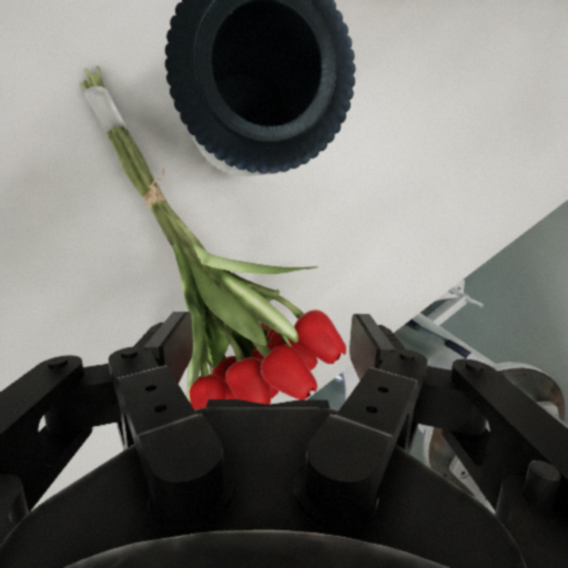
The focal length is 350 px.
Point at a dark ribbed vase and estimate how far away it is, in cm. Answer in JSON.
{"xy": [220, 61], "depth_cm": 27.9}
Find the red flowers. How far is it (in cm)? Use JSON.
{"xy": [215, 306], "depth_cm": 27.6}
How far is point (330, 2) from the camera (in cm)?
16.6
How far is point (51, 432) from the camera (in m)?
0.100
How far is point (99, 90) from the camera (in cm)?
29.6
